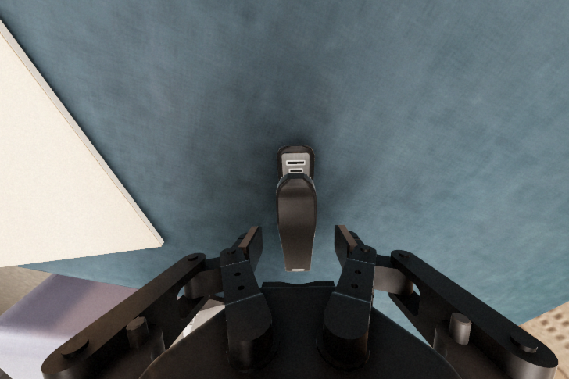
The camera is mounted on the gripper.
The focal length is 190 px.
For pixel [69, 264], give the up-or-down offset from the gripper's boresight in the wrist image. Answer in centimeters. Answer in JSON. Use signs: + is up.
=> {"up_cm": -6.9}
For pixel [20, 199], give the up-or-down offset from the gripper's boresight in the wrist image. Answer in centimeters. Answer in JSON. Positive means up.
=> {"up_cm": 2.3}
For pixel [318, 162], give the up-or-down offset from the gripper's boresight in the wrist image. Answer in centimeters. Answer in JSON. Positive means up.
=> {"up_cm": 5.7}
Exercise: find the lateral displacement from the fingertips to pixel [318, 162]. Answer in centimeters. Answer in JSON. Count left as positive.
=> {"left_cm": -1.8}
How much approach distance remains between the fingertips and pixel [318, 162]? Answer in centimeters. Answer in JSON.
=> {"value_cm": 3.1}
What distance is pixel [69, 264] from the camera at? Answer in centimeters. Answer in JSON.
=> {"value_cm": 23.5}
